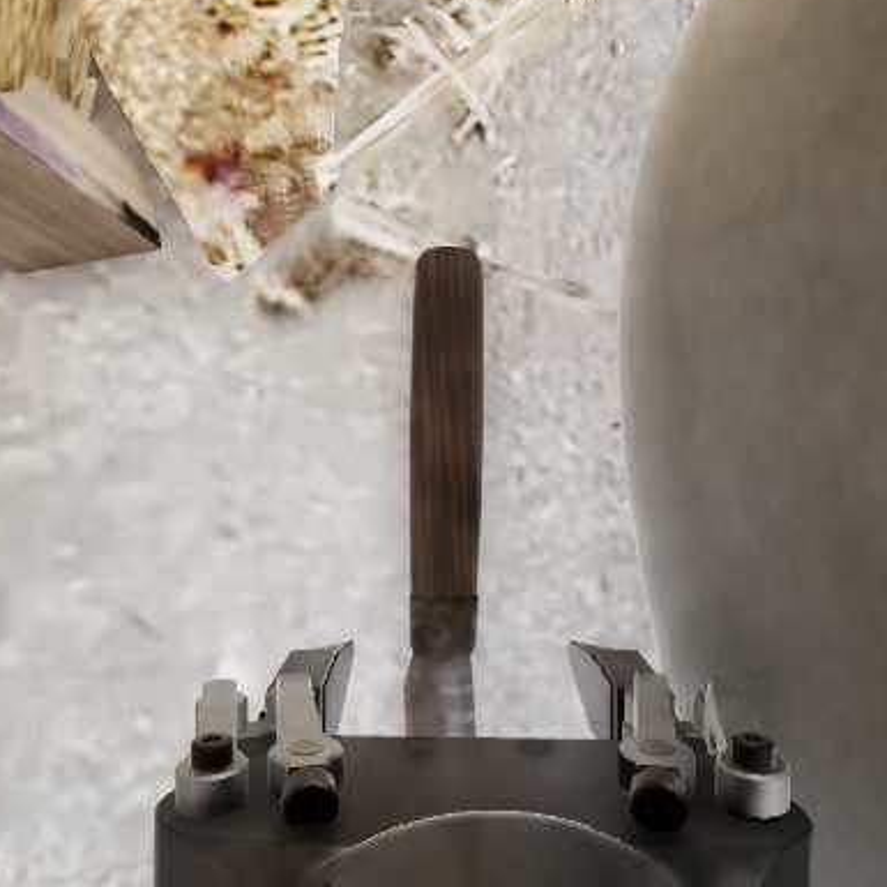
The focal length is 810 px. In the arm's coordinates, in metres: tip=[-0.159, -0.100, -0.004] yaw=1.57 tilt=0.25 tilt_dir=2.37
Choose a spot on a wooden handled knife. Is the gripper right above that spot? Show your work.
Wooden handled knife: at (434, 487)
Going straight down, the gripper lands at: (438, 635)
Error right in the image ≈ -0.001 m
Error up in the image ≈ 0.049 m
Image right, in the arm's axes = (cos(yaw), sin(yaw)) = (cos(1.57), sin(1.57)) = (0.001, 1.000)
Image up, in the arm's axes = (-sin(yaw), cos(yaw)) = (-1.000, 0.001)
Move = error right × image right + error up × image up = -0.001 × (0.001, 1.000) + 0.049 × (-1.000, 0.001) = (-0.049, -0.001) m
Goal = tip + move = (-0.159, -0.100) + (-0.049, -0.001) = (-0.208, -0.101) m
Length of the move = √((-0.049)² + (-0.001)²) = 0.049 m
Lined up (within 0.02 m)? 0.049 ≥ 0.02, so no
